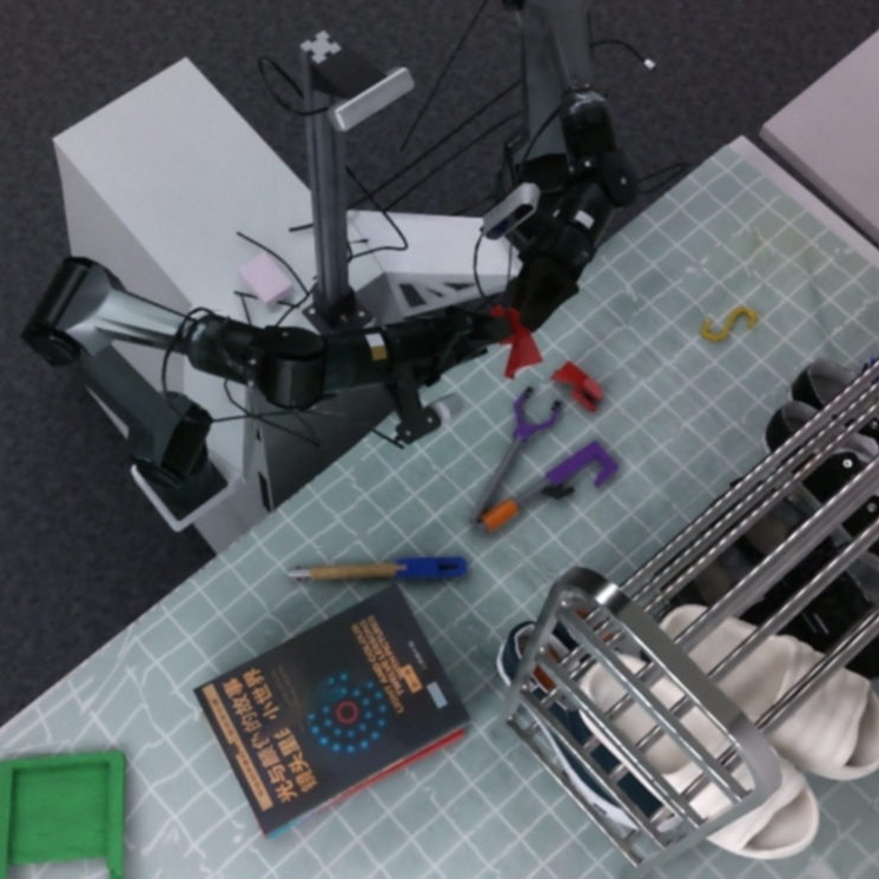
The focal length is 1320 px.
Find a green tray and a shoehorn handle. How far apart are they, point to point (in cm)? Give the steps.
Green tray: pixel (46, 826), depth: about 150.7 cm
Shoehorn handle: pixel (429, 570), depth: about 162.5 cm
Difference in the image plane: about 52.2 cm
Depth difference = 162.5 - 150.7 = 11.8 cm
Straight-line distance = sqrt(difference in the image plane^2 + depth difference^2) = sqrt(52.2^2 + 11.8^2) = 53.5 cm
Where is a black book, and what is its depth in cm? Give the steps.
Location: (357, 705)
Opposite edges: (229, 763), (435, 654)
Apparent size = sqrt((435 - 229)^2 + (763 - 654)^2) = 233 px
Real size: about 25.8 cm
Depth = focal length * real size / apparent size = 1320 * 25.8 / 233 = 146.2 cm
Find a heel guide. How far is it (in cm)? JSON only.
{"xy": [523, 341], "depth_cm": 135.0}
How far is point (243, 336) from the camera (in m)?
1.230
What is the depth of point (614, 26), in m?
2.938
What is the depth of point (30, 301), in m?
2.673
